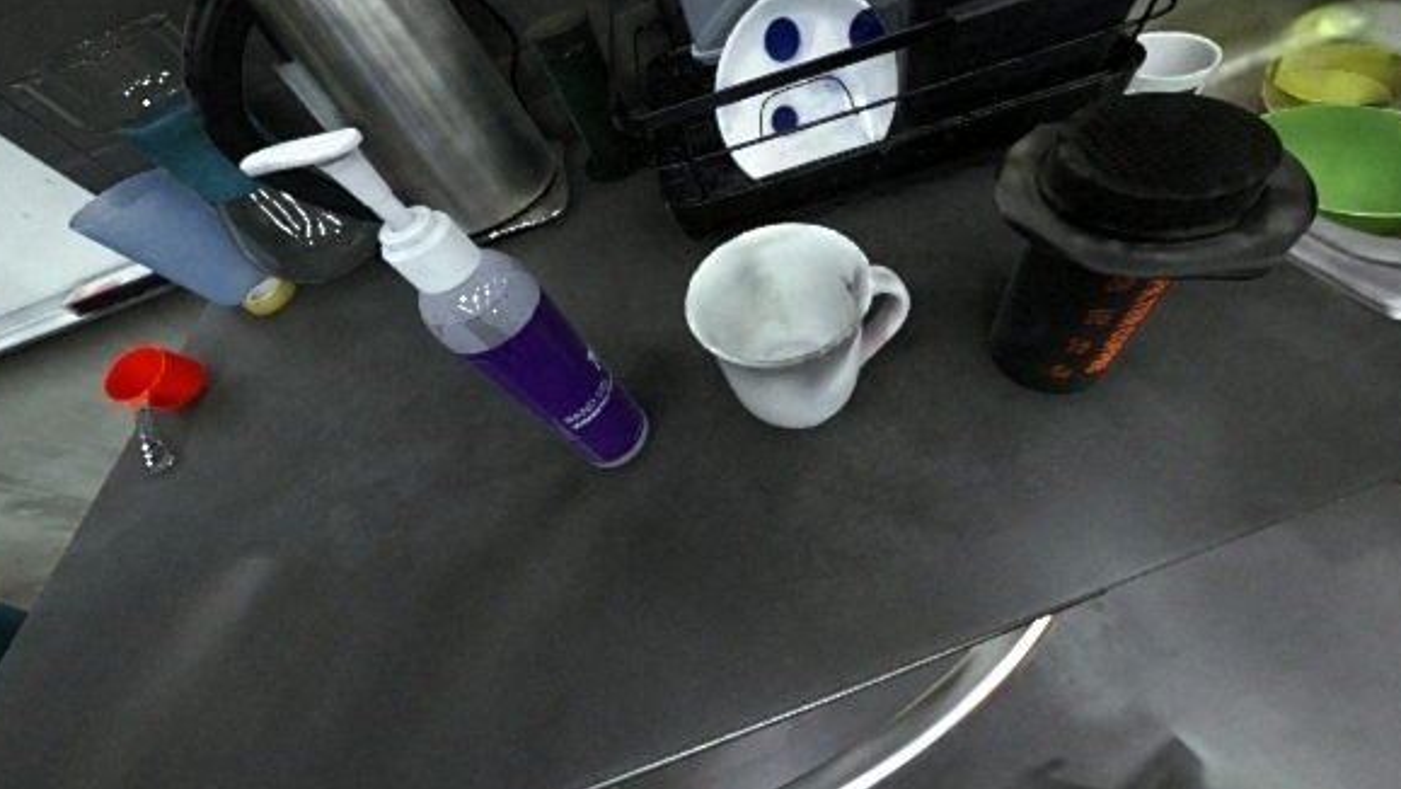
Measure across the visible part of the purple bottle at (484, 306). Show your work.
Real size ≈ 20.3 cm
Edges: (294, 140), (643, 445)
Apparent size = √((643 - 294)² + (445 - 140)²) = 463 px
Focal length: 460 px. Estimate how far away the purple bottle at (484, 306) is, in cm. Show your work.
Distance = focal length · real size / apparent size = 460 · 20.3 / 463 = 20.2 cm
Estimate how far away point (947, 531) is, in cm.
23.9
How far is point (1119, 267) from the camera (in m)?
0.166
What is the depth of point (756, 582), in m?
0.245
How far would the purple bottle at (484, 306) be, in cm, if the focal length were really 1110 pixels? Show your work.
Distance = focal length · real size / apparent size = 1110 · 20.3 / 463 = 48.7 cm
